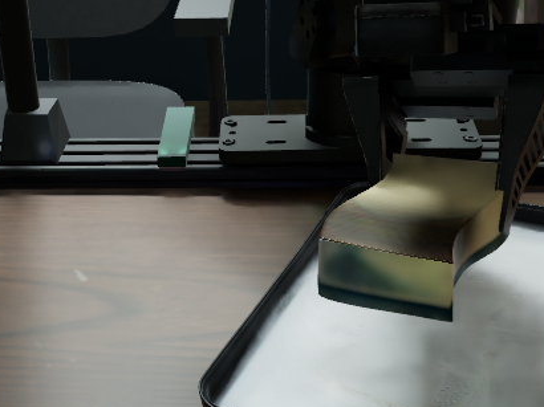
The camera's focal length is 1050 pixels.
The estimated depth of the tan sponge at <438, 216> from the camera is 500 millimetres.
The estimated depth of the point at <339, 118> from the camera is 779 millimetres.
The camera is separated from the point at <206, 27> by 1370 millimetres.
The camera's distance to the point at <352, 78> comes out to 546 millimetres.
The distance between the lens and the point at <466, 350> is 568 millimetres.
Along the camera's viewing axis, the point at <470, 178> is 537 millimetres out.
The depth of the point at <275, 399> is 527 millimetres.
